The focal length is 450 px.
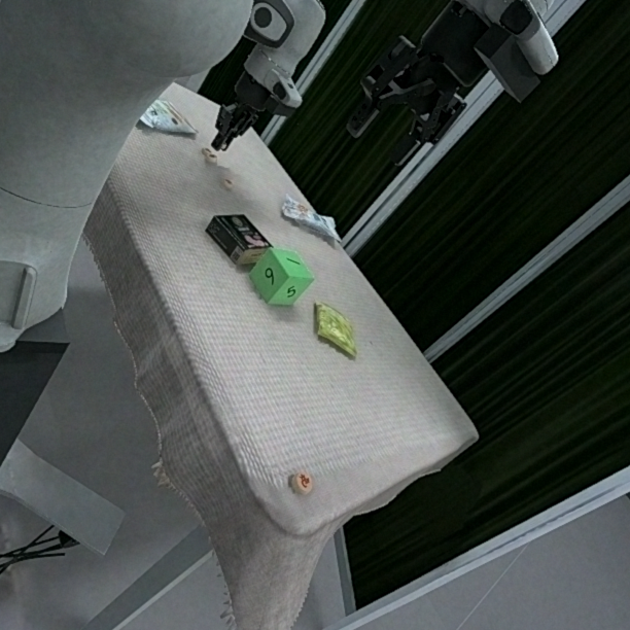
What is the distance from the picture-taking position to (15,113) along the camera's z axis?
11.75 inches

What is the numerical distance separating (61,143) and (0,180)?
58 mm

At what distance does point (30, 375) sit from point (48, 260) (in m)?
0.159

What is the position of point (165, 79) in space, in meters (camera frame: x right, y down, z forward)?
(-0.095, -0.148, 0.278)

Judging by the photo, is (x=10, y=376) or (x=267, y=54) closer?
(x=10, y=376)

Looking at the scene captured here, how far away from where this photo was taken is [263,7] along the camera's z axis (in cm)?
76.9

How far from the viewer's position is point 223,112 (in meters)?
0.899

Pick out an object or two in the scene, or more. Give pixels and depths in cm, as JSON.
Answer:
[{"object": "green number cube", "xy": [275, 267], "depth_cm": 73.5}, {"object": "black box", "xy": [243, 249], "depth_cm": 75.5}, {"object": "yellow green snack bag", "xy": [337, 322], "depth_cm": 81.6}]

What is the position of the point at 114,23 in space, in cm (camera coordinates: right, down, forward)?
(-10.2, -14.9, 22.5)

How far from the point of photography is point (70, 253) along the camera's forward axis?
419 millimetres

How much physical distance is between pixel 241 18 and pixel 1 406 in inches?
18.63

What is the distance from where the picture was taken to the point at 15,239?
35.9 cm

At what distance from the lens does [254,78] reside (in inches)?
35.00

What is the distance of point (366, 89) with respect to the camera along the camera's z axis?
47.4 centimetres

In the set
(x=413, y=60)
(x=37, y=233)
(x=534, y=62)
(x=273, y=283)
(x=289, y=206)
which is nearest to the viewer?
(x=37, y=233)

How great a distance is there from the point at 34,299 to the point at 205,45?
280mm

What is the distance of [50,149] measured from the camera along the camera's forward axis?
31.8 centimetres

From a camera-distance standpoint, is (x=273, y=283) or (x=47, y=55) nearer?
(x=47, y=55)
